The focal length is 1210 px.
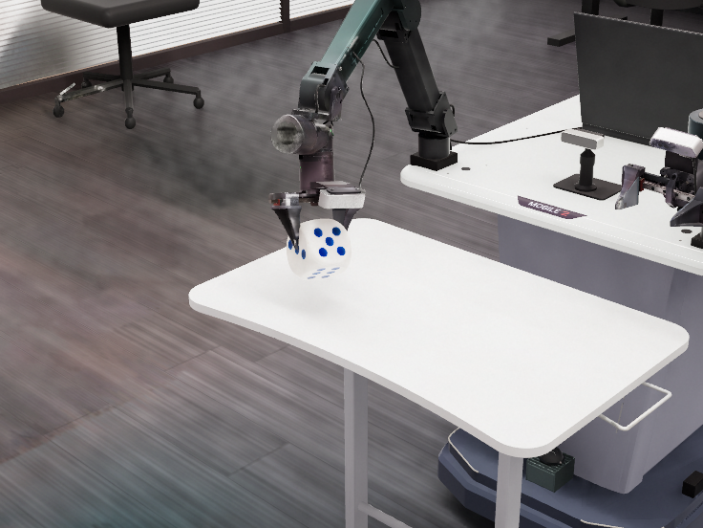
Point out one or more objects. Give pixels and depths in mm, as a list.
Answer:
- white die (322, 244): 1935 mm

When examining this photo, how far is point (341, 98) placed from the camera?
1952 mm

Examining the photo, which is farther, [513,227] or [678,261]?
[513,227]

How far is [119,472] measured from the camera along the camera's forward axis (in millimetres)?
2719

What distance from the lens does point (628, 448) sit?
7.718ft

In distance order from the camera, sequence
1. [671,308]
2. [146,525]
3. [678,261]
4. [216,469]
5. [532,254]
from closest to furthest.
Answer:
[678,261]
[671,308]
[532,254]
[146,525]
[216,469]

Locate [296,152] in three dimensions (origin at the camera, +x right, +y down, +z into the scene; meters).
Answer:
(-0.086, -0.174, 1.897)

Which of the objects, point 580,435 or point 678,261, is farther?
point 580,435

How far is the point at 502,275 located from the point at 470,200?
0.655ft

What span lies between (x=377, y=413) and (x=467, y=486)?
49.2 centimetres

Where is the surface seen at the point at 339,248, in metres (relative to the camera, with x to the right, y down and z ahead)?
(-0.019, -0.025, 1.949)

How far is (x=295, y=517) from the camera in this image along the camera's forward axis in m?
2.566

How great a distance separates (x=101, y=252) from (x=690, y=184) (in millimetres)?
2372

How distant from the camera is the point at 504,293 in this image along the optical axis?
2041 millimetres

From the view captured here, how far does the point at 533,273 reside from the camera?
7.766 ft

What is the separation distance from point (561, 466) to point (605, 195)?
1.869 feet

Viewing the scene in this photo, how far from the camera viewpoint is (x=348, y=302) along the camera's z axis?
201.2cm

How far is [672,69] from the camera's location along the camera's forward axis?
2303mm
